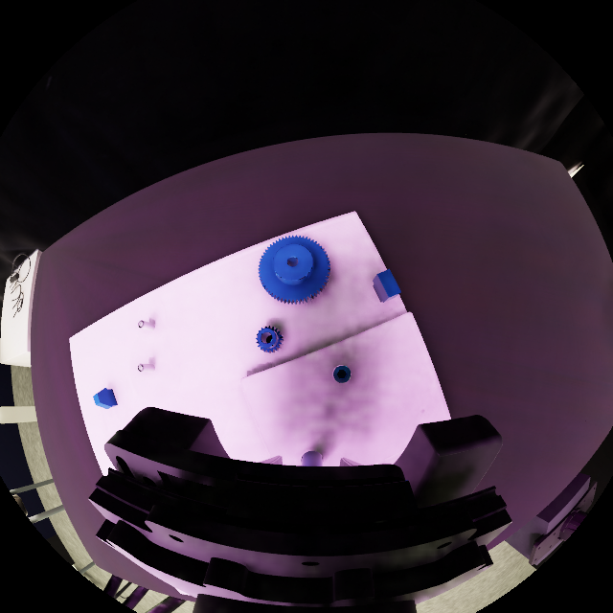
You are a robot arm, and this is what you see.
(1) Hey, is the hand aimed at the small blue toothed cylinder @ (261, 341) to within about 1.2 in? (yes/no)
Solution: No
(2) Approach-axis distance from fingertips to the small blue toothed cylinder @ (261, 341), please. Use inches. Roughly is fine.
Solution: 2 in
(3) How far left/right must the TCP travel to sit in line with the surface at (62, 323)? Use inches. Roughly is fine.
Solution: 14 in left
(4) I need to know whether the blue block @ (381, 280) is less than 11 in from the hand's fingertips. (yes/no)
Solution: Yes
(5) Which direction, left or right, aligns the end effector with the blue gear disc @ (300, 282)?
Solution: Left
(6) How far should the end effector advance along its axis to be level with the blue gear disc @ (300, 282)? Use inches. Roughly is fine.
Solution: 3 in
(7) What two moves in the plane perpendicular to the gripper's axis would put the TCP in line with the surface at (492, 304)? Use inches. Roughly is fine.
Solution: 8 in right, 3 in up
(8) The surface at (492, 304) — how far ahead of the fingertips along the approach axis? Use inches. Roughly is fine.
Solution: 4 in
